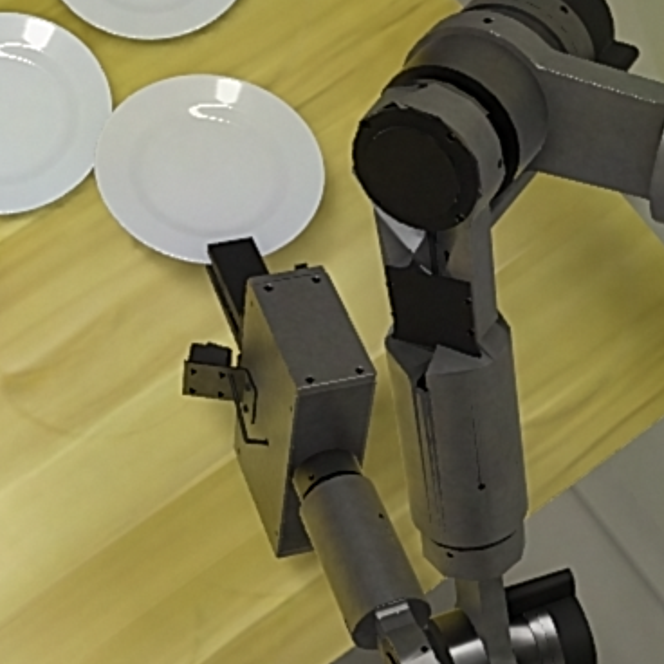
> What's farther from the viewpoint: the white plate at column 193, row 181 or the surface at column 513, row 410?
the white plate at column 193, row 181
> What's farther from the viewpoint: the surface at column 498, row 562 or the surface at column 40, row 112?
the surface at column 40, row 112
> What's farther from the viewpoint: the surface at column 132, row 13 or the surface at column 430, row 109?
the surface at column 132, row 13
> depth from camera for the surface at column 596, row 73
about 0.652 meters
